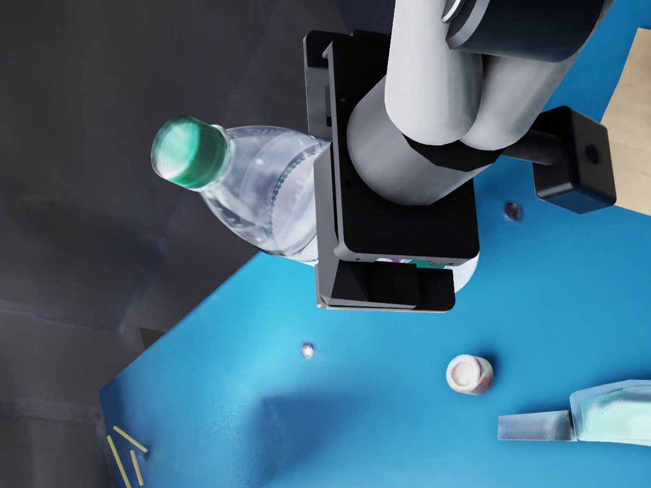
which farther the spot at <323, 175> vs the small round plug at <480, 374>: small round plug at <480, 374>
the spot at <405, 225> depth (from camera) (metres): 0.44
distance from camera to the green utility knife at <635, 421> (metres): 0.51
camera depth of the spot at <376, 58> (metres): 0.46
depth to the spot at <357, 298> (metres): 0.45
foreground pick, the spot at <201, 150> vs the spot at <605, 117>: spot at <201, 150>
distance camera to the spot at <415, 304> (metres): 0.46
